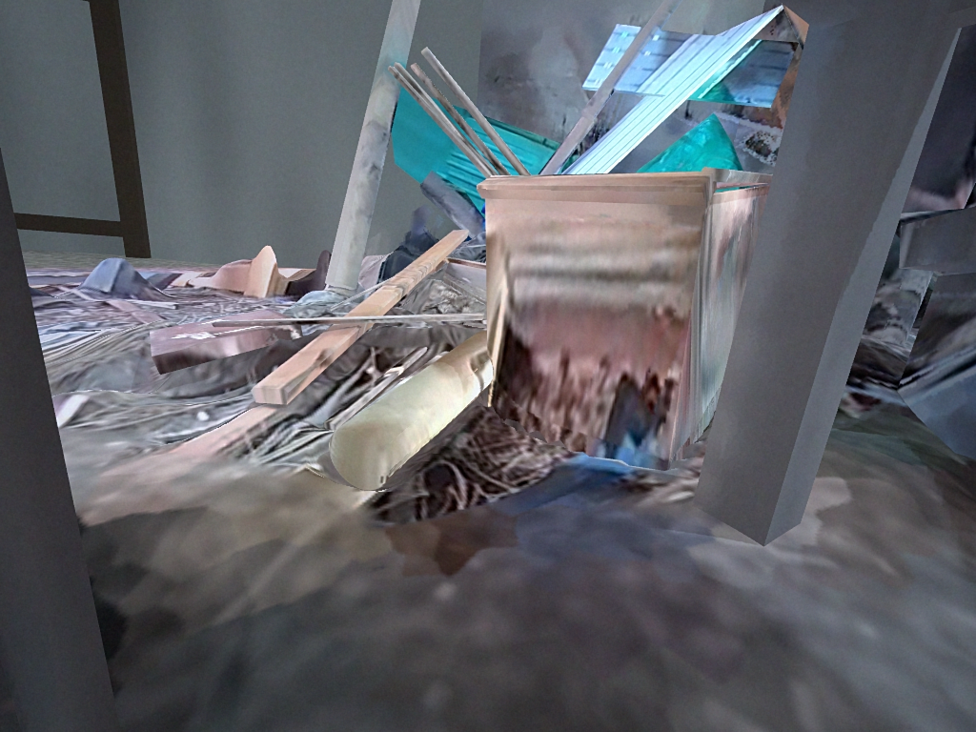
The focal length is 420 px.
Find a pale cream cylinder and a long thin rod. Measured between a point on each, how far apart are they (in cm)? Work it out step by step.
Pale cream cylinder: pixel (367, 464), depth ~ 26.3 cm
Long thin rod: pixel (227, 323), depth ~ 40.5 cm
Gap in the image plane ~ 20.3 cm
Depth gap = 40.5 - 26.3 = 14.2 cm
Distance = sqrt(gap in the image plane**2 + depth gap**2) = sqrt(20.3**2 + 14.2**2) = 24.8 cm
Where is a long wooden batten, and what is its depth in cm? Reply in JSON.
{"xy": [309, 356], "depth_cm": 37.9}
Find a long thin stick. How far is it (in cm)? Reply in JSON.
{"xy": [483, 161], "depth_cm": 35.4}
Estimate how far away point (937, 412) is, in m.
0.321
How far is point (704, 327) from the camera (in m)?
0.300
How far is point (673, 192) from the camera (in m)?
0.245
